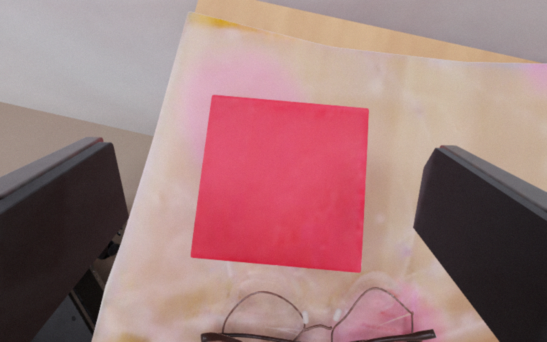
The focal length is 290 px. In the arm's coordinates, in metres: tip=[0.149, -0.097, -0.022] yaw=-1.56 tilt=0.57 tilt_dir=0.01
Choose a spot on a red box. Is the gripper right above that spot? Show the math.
Red box: pixel (253, 185)
Going straight down, the gripper lands at: (270, 193)
Error right in the picture ≈ -0.006 m
Error up in the picture ≈ 0.003 m
Picture right, in the arm's axes = (cos(yaw), sin(yaw)) = (cos(-1.56), sin(-1.56)) = (0.011, -1.000)
Picture up, in the arm's axes = (-sin(yaw), cos(yaw)) = (1.000, 0.011)
Move = error right * picture right + error up * picture up = -0.006 * (0.011, -1.000) + 0.003 * (1.000, 0.011) = (0.003, 0.006) m
Target = tip + move = (0.149, -0.097) + (0.003, 0.006) = (0.152, -0.091) m
Length of the move = sqrt(0.003^2 + 0.006^2) = 0.007 m
Lined up (within 0.02 m)? 0.007 < 0.02, so yes
